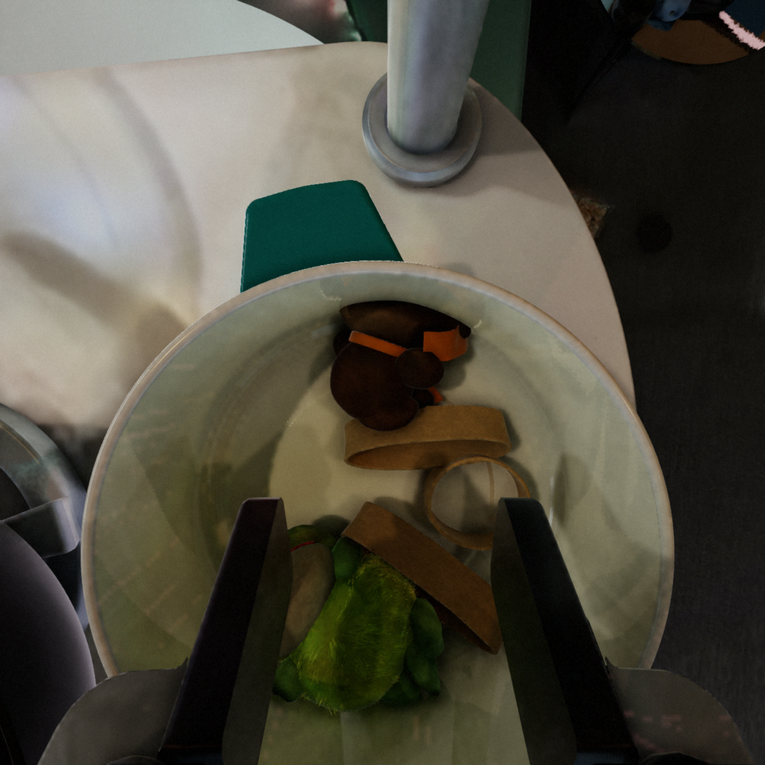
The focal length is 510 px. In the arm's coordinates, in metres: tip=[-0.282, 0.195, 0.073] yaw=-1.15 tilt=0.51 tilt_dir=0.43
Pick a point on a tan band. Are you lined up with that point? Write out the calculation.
Tan band: at (373, 451)
Spot straight below the gripper: (389, 460)
Offset right in the image ≈ -0.005 m
Offset up in the image ≈ 0.002 m
Image right, in the arm's axes = (cos(yaw), sin(yaw)) = (cos(-1.15), sin(-1.15)) = (0.408, -0.913)
Image up, in the arm's axes = (-sin(yaw), cos(yaw)) = (0.913, 0.408)
Move = offset right * image right + offset up * image up = -0.005 * (0.408, -0.913) + 0.002 * (0.913, 0.408) = (0.000, 0.005) m
Goal = tip + move = (-0.282, 0.195) + (0.000, 0.005) = (-0.282, 0.200) m
Length of the move = sqrt(0.000^2 + 0.005^2) = 0.005 m
Lined up (within 0.02 m)? 0.005 < 0.02, so yes
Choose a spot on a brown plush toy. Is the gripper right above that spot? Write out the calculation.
Brown plush toy: at (372, 380)
Spot straight below the gripper: (389, 460)
Offset right in the image ≈ -0.005 m
Offset up in the image ≈ 0.025 m
Image right, in the arm's axes = (cos(yaw), sin(yaw)) = (cos(-1.15), sin(-1.15)) = (0.408, -0.913)
Image up, in the arm's axes = (-sin(yaw), cos(yaw)) = (0.913, 0.408)
Move = offset right * image right + offset up * image up = -0.005 * (0.408, -0.913) + 0.025 * (0.913, 0.408) = (0.021, 0.015) m
Goal = tip + move = (-0.282, 0.195) + (0.021, 0.015) = (-0.261, 0.210) m
Length of the move = sqrt(0.021^2 + 0.015^2) = 0.026 m
Lined up (within 0.02 m)? 0.026 >= 0.02, so no
